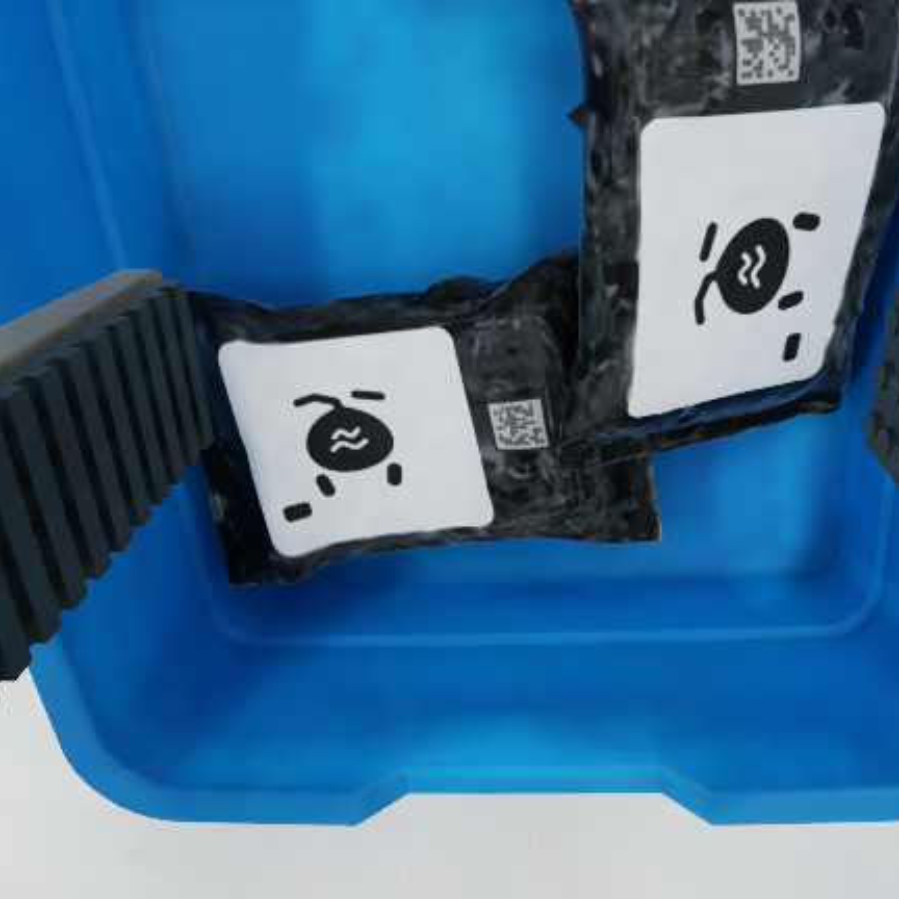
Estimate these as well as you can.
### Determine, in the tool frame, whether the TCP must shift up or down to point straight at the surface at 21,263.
down

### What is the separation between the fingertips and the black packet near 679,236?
8.4 centimetres

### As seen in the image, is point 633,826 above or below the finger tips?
below

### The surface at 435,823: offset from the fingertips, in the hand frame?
left: 3.9 centimetres, then down: 24.2 centimetres, then forward: 12.0 centimetres

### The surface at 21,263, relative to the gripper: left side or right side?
left

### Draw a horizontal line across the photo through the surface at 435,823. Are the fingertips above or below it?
above

